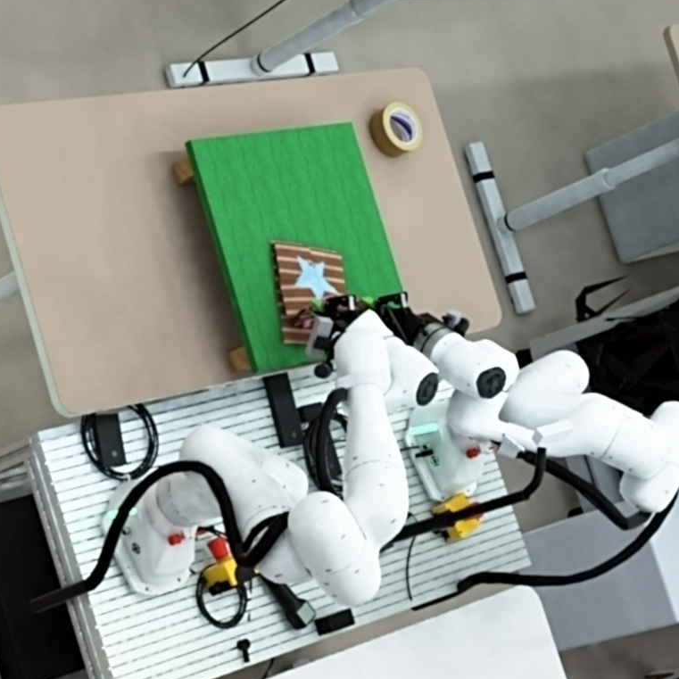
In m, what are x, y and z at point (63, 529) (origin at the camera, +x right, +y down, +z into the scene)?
(-0.517, 0.356, 4.195)

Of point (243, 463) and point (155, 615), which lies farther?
point (155, 615)

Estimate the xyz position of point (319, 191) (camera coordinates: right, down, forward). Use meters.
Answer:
(-0.040, -0.300, 4.514)

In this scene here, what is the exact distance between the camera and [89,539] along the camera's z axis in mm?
4219

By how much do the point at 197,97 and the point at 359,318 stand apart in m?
0.680

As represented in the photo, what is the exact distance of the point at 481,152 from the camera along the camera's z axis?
6.306 meters

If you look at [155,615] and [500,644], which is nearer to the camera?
[155,615]

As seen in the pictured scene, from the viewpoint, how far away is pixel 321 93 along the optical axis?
4737mm

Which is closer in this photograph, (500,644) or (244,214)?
(244,214)

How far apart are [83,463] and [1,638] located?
0.637 metres

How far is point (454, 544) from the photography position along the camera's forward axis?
189.17 inches

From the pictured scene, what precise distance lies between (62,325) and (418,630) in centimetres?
109.3

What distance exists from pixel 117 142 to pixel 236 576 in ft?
2.863

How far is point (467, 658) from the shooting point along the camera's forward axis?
15.672ft

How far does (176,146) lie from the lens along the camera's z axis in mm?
4436

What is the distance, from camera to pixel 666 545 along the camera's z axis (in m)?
5.682

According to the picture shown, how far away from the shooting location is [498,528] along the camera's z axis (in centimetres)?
490.2
